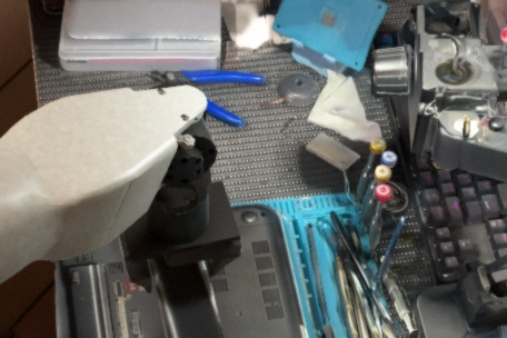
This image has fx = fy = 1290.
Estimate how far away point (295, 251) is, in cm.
134.6
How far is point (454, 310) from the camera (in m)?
1.29
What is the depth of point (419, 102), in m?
1.15
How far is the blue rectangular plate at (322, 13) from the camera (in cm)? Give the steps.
Physical size ≈ 11.8 cm
Edge pixels: (280, 3), (371, 46)
Size in pixels = √((371 − 280)² + (46 − 3)²) = 101 px
Depth = focal length × physical size / size in pixels = 1290 × 11.8 / 101 = 150.7 cm
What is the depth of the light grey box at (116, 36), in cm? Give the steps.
Physical size ≈ 18.3 cm
Edge pixels: (60, 36), (221, 36)
Size in pixels = 221 − 60 = 161 px
Depth = focal length × physical size / size in pixels = 1290 × 18.3 / 161 = 146.6 cm
